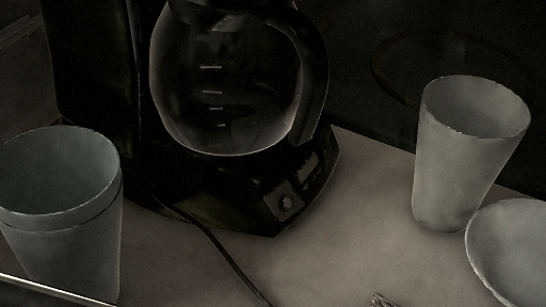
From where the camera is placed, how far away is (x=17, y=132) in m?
0.669

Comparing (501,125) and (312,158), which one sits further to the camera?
(312,158)

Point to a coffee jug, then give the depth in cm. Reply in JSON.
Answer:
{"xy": [203, 65], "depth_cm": 50.8}

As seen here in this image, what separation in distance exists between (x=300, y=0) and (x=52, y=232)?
0.590 meters

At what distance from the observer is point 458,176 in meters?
0.540

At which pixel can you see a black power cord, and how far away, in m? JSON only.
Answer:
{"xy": [249, 283], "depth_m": 0.525}

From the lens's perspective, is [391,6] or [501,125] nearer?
[501,125]

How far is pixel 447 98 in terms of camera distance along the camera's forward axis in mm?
582

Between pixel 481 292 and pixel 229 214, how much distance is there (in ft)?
0.741

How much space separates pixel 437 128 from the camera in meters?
0.522

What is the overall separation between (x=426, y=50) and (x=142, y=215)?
16.97 inches

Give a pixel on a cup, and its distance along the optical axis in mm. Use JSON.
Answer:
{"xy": [51, 177], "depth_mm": 485}

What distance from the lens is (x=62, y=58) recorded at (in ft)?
1.807

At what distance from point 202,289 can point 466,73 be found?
44.1 cm

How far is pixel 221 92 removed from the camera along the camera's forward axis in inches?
20.26

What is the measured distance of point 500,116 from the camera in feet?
1.872

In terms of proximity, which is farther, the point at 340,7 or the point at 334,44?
the point at 340,7

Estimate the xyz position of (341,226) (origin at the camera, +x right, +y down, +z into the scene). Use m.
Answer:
(0.064, 0.068, 0.600)

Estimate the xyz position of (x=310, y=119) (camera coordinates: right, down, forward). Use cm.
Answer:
(3.0, -2.7, 51.8)

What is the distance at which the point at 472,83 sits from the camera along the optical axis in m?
0.574
